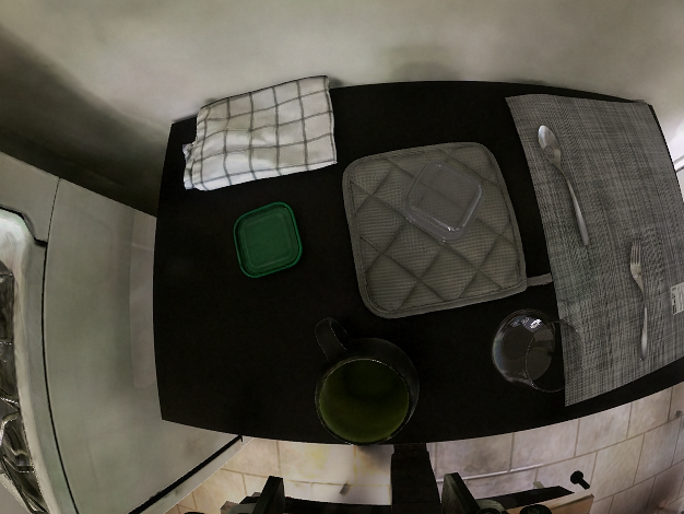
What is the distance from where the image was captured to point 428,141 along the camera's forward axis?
1.303 ft

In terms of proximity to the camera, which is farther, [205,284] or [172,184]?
[172,184]

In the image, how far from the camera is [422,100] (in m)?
0.408

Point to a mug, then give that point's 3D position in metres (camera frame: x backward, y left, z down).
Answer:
(384, 385), at (-0.354, -0.049, 0.153)

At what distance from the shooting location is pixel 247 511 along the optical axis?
0.344 feet

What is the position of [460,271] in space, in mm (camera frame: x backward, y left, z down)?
(-356, -140, 17)

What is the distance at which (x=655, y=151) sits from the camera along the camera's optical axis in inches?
13.06

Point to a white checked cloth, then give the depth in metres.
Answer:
(292, 139), 0.416 metres

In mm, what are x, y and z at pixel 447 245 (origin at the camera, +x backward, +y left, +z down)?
(-366, -127, -14)

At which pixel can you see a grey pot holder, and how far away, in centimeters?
(417,265), 36.6 centimeters

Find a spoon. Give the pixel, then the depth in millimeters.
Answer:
[547, 141], 363 millimeters

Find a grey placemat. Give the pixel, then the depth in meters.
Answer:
[629,145], 0.343 meters

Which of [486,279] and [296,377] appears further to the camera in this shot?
[296,377]

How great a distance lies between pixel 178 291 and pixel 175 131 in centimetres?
27.8

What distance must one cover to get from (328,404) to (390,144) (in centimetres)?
33.2

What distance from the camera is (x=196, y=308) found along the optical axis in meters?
0.416

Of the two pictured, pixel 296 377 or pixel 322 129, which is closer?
pixel 296 377

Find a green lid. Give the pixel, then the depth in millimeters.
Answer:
(268,224), 410 millimeters

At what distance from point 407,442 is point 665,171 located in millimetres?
610

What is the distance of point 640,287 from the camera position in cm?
30.5

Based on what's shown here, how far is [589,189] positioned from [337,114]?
384 mm

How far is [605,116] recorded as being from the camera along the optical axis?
356 mm

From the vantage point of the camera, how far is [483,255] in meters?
0.356
